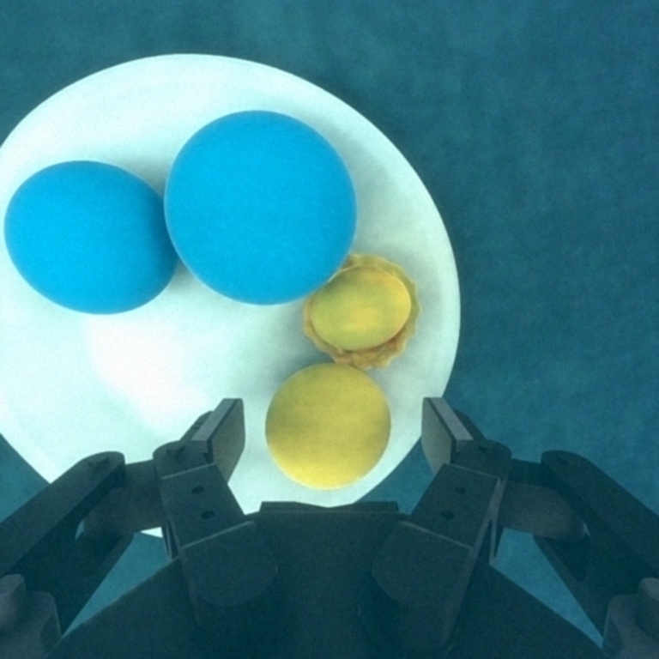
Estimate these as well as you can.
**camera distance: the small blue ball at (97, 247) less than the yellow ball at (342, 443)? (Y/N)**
Y

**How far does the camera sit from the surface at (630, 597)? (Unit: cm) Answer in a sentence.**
From the lens, the surface at (630, 597) is about 6.9 centimeters away.

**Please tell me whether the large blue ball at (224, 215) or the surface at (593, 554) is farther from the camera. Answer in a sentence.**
Between the large blue ball at (224, 215) and the surface at (593, 554), the object deeper in the scene is the large blue ball at (224, 215).

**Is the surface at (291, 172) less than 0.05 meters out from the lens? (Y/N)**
N

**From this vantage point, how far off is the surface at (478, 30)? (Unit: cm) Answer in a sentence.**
Measured from the camera, the surface at (478, 30) is 15.3 centimeters away.

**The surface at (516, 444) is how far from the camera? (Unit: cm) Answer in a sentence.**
The surface at (516, 444) is at a depth of 20.2 centimeters.

